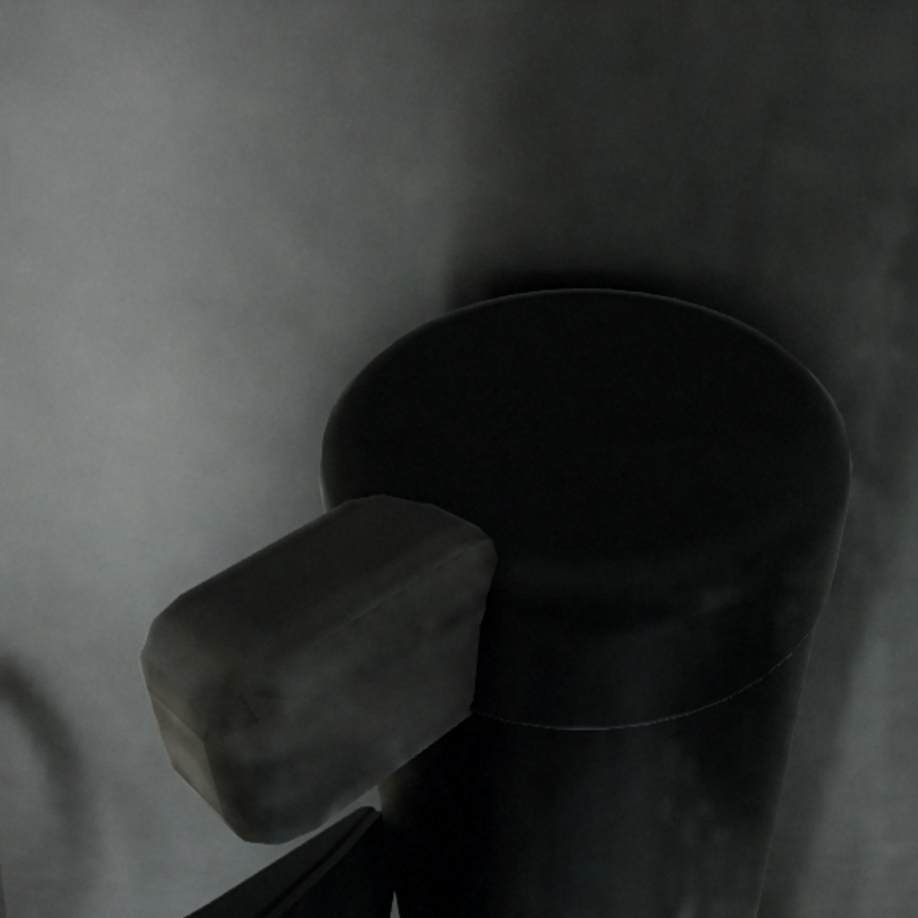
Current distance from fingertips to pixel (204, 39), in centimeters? 9.0 centimeters
